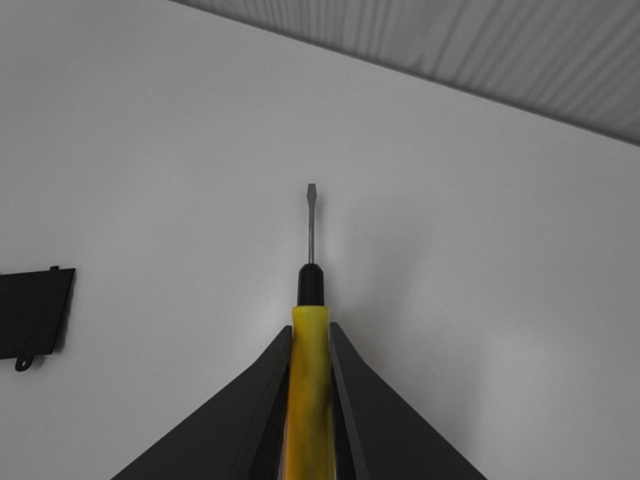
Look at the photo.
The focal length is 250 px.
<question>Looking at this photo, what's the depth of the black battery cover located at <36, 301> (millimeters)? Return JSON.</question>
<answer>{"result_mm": 133}</answer>
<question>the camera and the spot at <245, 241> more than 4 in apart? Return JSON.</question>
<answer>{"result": true}</answer>
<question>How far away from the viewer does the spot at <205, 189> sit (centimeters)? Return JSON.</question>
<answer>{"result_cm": 15.8}</answer>
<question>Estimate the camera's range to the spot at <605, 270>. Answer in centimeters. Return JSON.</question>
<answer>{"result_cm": 14.6}</answer>
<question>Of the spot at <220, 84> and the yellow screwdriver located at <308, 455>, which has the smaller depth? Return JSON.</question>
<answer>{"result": "yellow screwdriver located at <308, 455>"}</answer>
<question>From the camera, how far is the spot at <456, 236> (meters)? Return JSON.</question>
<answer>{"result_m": 0.151}</answer>
